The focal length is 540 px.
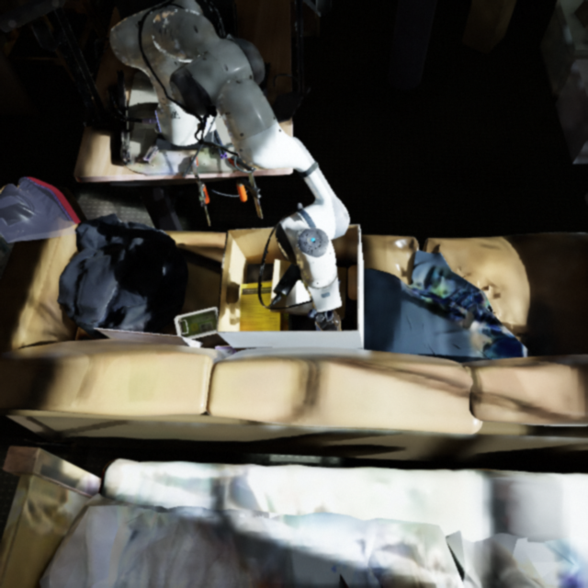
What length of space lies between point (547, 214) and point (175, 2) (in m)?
1.851

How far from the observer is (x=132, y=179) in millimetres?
1681

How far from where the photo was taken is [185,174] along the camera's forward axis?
5.281 feet

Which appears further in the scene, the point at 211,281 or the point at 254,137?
the point at 211,281

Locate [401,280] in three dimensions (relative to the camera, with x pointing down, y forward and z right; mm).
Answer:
(-42, 1716, 340)

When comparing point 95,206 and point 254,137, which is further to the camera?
point 95,206

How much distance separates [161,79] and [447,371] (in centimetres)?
105.2

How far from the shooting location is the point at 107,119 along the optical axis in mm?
1780

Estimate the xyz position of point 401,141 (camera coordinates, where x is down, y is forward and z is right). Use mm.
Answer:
(-757, 2686, 533)

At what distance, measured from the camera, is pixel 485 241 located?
1797 mm

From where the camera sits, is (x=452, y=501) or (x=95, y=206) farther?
(x=95, y=206)

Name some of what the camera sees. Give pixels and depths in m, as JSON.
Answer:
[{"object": "dark hoodie", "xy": [142, 267], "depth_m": 1.645}, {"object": "sofa back cushion", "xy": [536, 378], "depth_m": 1.178}]

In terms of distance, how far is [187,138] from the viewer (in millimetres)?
1629

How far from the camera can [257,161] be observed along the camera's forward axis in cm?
116.2

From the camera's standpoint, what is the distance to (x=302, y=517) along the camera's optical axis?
3.823 ft

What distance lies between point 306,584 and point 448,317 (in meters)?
0.920

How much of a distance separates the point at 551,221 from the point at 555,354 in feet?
3.380

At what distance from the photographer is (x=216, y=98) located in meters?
1.140
